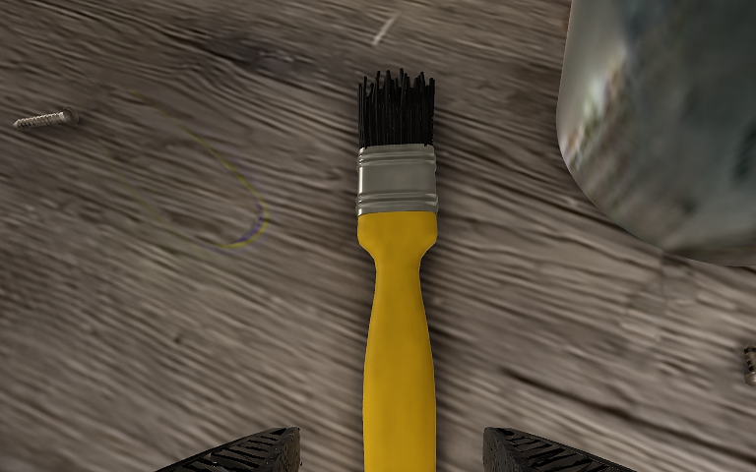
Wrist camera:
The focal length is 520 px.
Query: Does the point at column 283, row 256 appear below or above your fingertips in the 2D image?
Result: The point at column 283, row 256 appears above the fingertips in the 2D image.
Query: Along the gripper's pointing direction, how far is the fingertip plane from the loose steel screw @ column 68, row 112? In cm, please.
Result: Projected onto the approach axis, the distance from the fingertips to the loose steel screw @ column 68, row 112 comes to 8.4 cm.
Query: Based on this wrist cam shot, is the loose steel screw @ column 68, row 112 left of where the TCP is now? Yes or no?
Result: Yes
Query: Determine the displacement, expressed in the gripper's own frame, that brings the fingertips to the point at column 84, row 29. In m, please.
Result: In the end effector's frame, the offset from the fingertips to the point at column 84, row 29 is 0.130 m to the left, 0.122 m up and 0.121 m forward.
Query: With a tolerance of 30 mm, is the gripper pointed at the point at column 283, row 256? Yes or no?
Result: No
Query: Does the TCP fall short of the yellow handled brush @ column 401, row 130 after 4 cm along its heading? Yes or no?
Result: Yes
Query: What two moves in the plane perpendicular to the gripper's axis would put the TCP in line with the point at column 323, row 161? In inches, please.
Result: The in-plane displacement from the gripper axis to the point at column 323, row 161 amounts to 0.9 in to the left and 2.6 in up.
